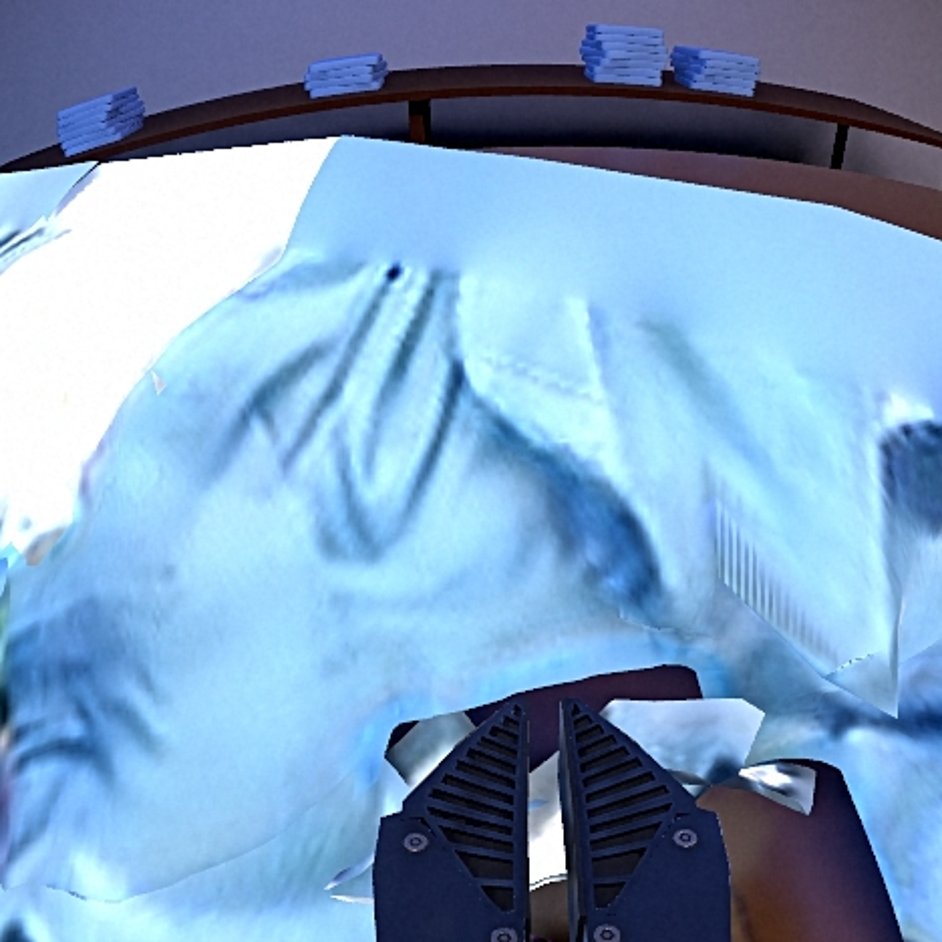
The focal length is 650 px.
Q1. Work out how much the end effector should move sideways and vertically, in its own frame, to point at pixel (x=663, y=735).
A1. Right by 0.042 m; down by 0.033 m

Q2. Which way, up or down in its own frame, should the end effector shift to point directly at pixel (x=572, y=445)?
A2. Up

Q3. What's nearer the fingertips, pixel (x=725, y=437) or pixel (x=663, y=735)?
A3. Pixel (x=663, y=735)

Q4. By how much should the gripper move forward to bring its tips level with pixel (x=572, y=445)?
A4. 0.064 m

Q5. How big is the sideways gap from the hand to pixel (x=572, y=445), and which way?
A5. Right by 0.010 m

